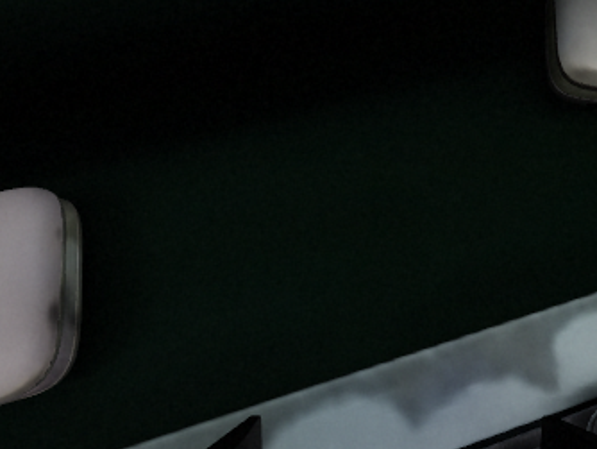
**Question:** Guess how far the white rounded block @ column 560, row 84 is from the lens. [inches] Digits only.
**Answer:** 7.5

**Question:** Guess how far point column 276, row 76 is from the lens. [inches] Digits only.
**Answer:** 9.4

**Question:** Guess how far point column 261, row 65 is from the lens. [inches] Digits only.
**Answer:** 9.6

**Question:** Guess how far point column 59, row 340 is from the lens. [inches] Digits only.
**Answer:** 7.0

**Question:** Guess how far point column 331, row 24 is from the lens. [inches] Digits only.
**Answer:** 9.8

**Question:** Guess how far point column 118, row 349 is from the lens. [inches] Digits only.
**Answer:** 7.8

